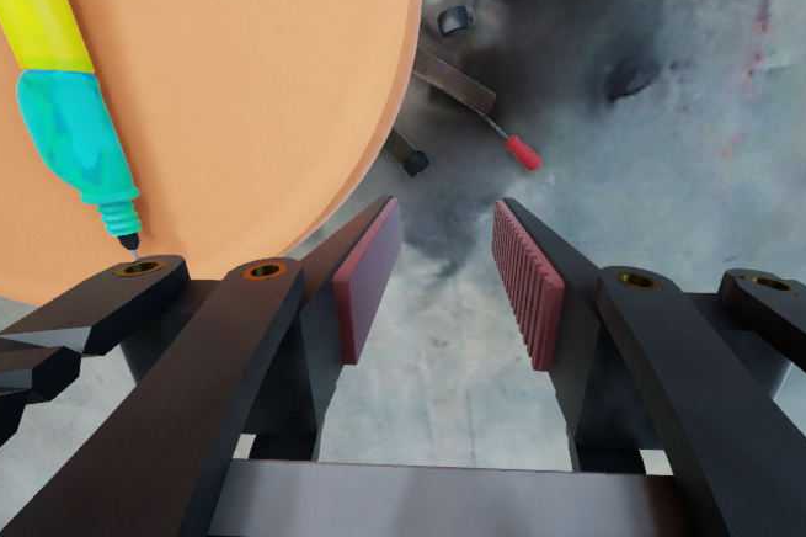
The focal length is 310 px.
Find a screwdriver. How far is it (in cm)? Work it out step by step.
Position in the image: (514, 143)
Endpoints: (484, 114), (537, 167)
Size in pixels = sqrt((537 - 484)^2 + (167 - 114)^2) = 75 px
Actual size ≈ 13.0 cm
Depth = focal length * actual size / size in pixels = 310 * 13.0 / 75 = 53.7 cm
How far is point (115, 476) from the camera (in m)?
0.020
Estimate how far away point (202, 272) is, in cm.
14.8
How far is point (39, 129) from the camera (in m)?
0.104
